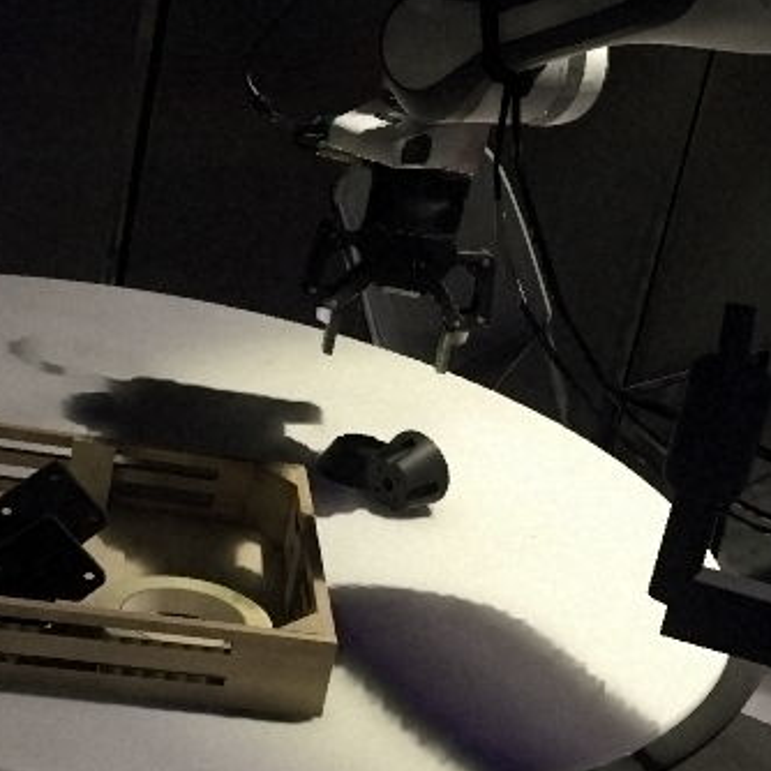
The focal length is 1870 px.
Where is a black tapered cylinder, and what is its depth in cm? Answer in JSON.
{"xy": [421, 462], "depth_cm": 145.4}
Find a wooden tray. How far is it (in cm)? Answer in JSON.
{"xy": [262, 559], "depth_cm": 132.8}
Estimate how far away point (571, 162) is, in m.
3.407
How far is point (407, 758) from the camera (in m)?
1.120
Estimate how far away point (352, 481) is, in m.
1.497
